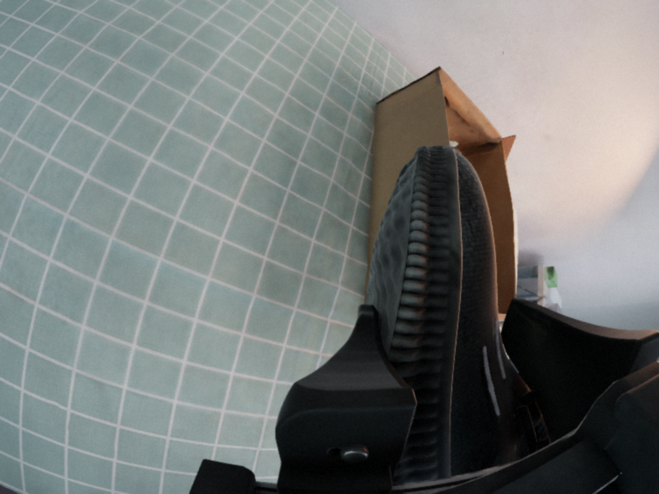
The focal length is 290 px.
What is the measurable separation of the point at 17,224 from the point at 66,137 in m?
0.086

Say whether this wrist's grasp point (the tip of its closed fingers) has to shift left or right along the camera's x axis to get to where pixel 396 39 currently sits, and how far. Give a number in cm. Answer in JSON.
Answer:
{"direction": "right", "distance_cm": 8.3}

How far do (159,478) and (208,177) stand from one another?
11.63 inches

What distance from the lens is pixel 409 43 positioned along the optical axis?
45.9 cm

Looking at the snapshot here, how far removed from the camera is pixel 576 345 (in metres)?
0.066

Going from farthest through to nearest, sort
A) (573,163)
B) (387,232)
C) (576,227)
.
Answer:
(576,227), (573,163), (387,232)

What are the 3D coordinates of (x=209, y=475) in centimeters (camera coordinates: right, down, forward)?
(-2.3, 4.4, 4.0)

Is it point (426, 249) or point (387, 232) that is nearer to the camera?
point (426, 249)

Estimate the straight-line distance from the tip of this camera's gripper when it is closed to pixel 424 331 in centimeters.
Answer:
5.2

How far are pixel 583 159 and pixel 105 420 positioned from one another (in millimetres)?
1016

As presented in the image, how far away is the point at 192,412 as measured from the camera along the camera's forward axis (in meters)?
0.211

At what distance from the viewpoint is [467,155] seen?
48.9cm

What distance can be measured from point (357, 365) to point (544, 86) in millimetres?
677

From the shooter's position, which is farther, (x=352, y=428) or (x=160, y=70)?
(x=160, y=70)

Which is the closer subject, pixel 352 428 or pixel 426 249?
pixel 352 428

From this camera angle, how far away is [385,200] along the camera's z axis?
13.95 inches

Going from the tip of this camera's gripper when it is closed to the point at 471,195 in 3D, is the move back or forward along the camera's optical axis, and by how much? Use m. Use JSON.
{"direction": "back", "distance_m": 0.024}

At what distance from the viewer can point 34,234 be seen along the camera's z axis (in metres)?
0.147

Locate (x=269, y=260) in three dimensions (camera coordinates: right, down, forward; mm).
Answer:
(-60, 13, 281)

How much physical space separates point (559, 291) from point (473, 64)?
62.03 inches

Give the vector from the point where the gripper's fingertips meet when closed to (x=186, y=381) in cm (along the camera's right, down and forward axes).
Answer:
(-17.4, 8.6, 10.0)

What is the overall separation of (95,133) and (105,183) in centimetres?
5.1

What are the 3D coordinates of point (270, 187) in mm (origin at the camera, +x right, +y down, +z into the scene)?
(-61, -62, 291)

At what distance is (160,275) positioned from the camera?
0.216 metres

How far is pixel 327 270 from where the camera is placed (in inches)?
12.64

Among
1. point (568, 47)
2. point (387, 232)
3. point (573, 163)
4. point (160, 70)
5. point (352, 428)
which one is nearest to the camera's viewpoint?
point (352, 428)

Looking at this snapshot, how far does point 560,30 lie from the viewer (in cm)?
29.4
